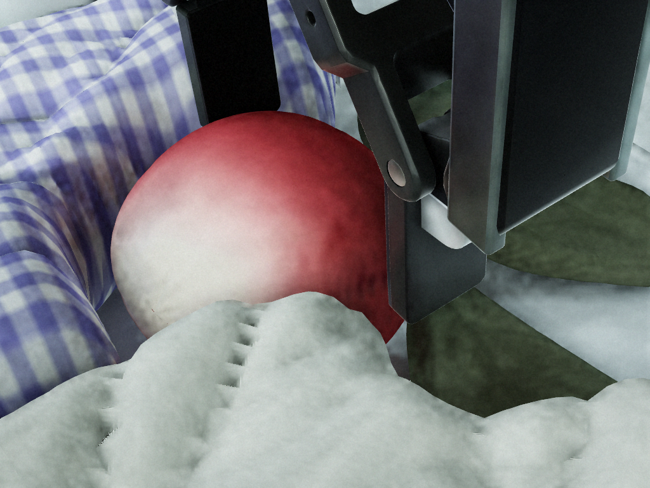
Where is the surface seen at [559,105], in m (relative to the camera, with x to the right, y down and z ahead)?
(0.034, -0.020, 0.131)

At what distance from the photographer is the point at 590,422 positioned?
0.167m

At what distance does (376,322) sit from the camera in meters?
0.219

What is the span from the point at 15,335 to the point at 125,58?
10.3 centimetres

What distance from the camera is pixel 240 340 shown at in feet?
0.598

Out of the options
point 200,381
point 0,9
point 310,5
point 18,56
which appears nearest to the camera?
point 310,5

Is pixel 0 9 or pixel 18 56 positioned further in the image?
pixel 0 9

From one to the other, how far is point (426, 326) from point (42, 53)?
0.428ft

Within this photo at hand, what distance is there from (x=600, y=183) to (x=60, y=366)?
7.48 inches

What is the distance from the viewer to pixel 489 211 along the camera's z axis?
0.455ft

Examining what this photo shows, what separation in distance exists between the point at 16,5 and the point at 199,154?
0.102 m

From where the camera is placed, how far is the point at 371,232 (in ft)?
0.707

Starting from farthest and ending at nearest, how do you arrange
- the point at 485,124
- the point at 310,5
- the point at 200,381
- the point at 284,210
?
the point at 284,210 → the point at 200,381 → the point at 310,5 → the point at 485,124

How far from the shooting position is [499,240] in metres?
0.144

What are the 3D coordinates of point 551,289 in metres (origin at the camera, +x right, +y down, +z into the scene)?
(0.071, 0.014, 0.287)

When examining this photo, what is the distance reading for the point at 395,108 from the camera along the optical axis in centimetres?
15.4

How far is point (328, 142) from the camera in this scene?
0.733 feet

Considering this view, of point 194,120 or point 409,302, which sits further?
point 194,120

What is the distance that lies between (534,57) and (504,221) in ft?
0.092

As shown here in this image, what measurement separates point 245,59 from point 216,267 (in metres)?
0.059

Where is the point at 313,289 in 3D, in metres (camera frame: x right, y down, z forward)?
(-0.003, 0.010, 0.208)

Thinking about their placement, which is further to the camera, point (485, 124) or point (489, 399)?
point (489, 399)

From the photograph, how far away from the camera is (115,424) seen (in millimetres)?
167
